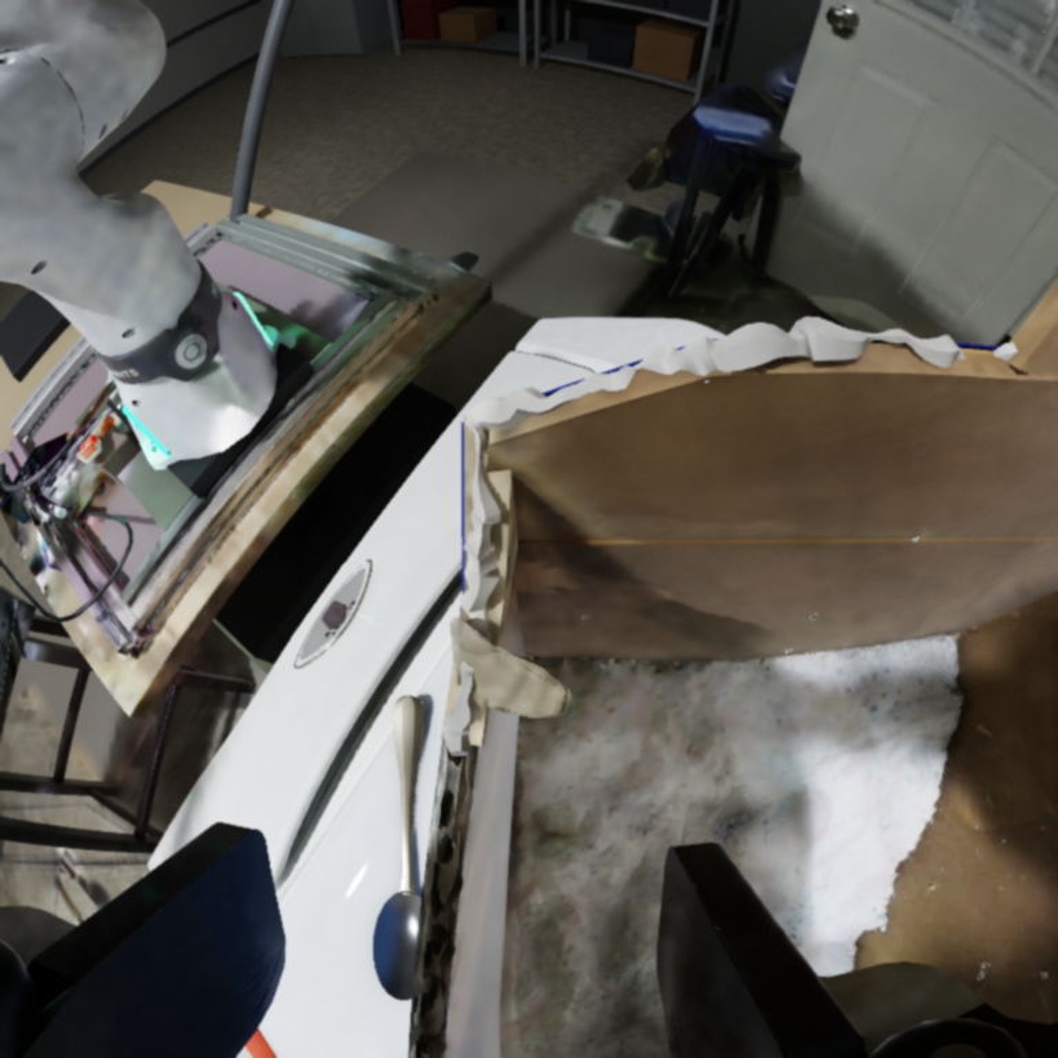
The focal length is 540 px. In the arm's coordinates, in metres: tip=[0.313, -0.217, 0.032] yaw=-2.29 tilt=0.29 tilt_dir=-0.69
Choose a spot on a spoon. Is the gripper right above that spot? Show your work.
Spoon: pixel (404, 926)
Spot straight below the gripper: (483, 868)
Offset right in the picture: about -0.063 m
Offset up in the picture: about -0.091 m
Picture right, in the arm's axes = (cos(yaw), sin(yaw)) = (cos(-2.29), sin(-2.29)) = (-0.659, -0.752)
Picture up, in the arm's axes = (-sin(yaw), cos(yaw)) = (0.752, -0.659)
Move = offset right * picture right + offset up * picture up = -0.063 * (-0.659, -0.752) + (-0.091) * (0.752, -0.659) = (-0.027, 0.107) m
Target = tip + move = (0.313, -0.217) + (-0.027, 0.107) = (0.286, -0.110) m
Distance to move = sqrt((-0.027)^2 + 0.107^2) = 0.110 m
Lined up (within 0.02 m)? 0.110 >= 0.02, so no
